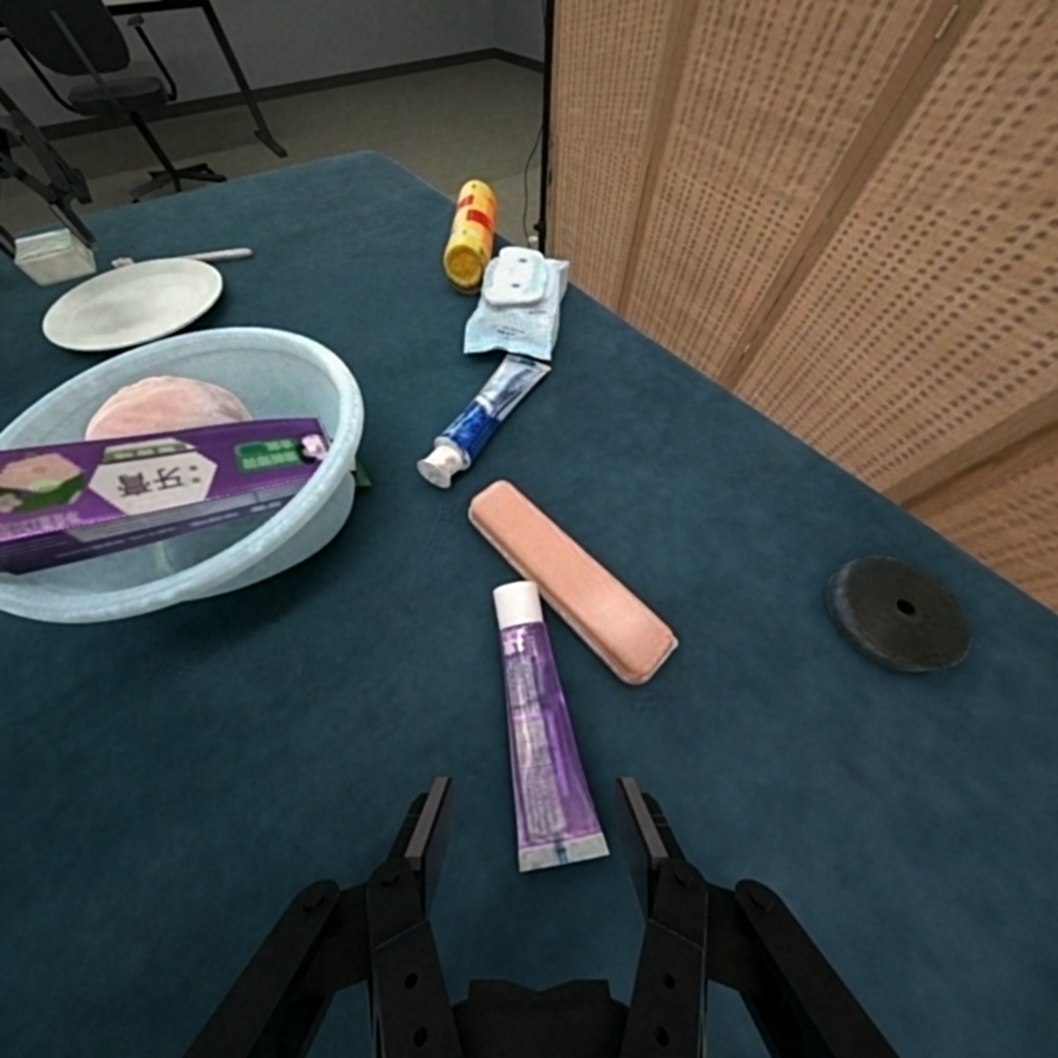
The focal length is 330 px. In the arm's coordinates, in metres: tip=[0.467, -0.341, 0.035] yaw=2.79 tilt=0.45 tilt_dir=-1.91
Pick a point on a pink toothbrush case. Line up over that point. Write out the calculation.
Pink toothbrush case: pixel (643, 644)
Going straight down, the gripper lands at: (533, 768)
Error right in the image ≈ 0.077 m
Error up in the image ≈ 0.071 m
Image right, in the arm's axes = (cos(yaw), sin(yaw)) = (cos(2.79), sin(2.79)) = (-0.939, 0.344)
Image up, in the arm's axes = (-sin(yaw), cos(yaw)) = (-0.344, -0.939)
Move = error right · image right + error up · image up = 0.077 · (-0.939, 0.344) + 0.071 · (-0.344, -0.939) = (-0.097, -0.040) m
Target = tip + move = (0.467, -0.341) + (-0.097, -0.040) = (0.370, -0.381) m
Distance to move = √((-0.097)² + (-0.040)²) = 0.105 m
Lined up before moving (within 0.02 m)? 0.105 ≥ 0.02, so no
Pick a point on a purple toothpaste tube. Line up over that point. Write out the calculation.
Purple toothpaste tube: pixel (552, 840)
Going straight down, the gripper lands at: (533, 768)
Error right in the image ≈ 0.011 m
Error up in the image ≈ -0.036 m
Image right, in the arm's axes = (cos(yaw), sin(yaw)) = (cos(2.79), sin(2.79)) = (-0.939, 0.344)
Image up, in the arm's axes = (-sin(yaw), cos(yaw)) = (-0.344, -0.939)
Move = error right · image right + error up · image up = 0.011 · (-0.939, 0.344) + (-0.036) · (-0.344, -0.939) = (0.002, 0.038) m
Target = tip + move = (0.467, -0.341) + (0.002, 0.038) = (0.469, -0.303) m
Distance to move = √(0.002² + 0.038²) = 0.038 m
Lined up before moving (within 0.02 m)? 0.038 ≥ 0.02, so no
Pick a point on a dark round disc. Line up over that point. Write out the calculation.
Dark round disc: pixel (910, 639)
Going straight down, the gripper lands at: (533, 768)
Error right in the image ≈ 0.270 m
Error up in the image ≈ 0.076 m
Image right, in the arm's axes = (cos(yaw), sin(yaw)) = (cos(2.79), sin(2.79)) = (-0.939, 0.344)
Image up, in the arm's axes = (-sin(yaw), cos(yaw)) = (-0.344, -0.939)
Move = error right · image right + error up · image up = 0.270 · (-0.939, 0.344) + 0.076 · (-0.344, -0.939) = (-0.280, 0.022) m
Target = tip + move = (0.467, -0.341) + (-0.280, 0.022) = (0.187, -0.319) m
Distance to move = √((-0.280)² + 0.022²) = 0.281 m
Lined up before moving (within 0.02 m)? 0.281 ≥ 0.02, so no
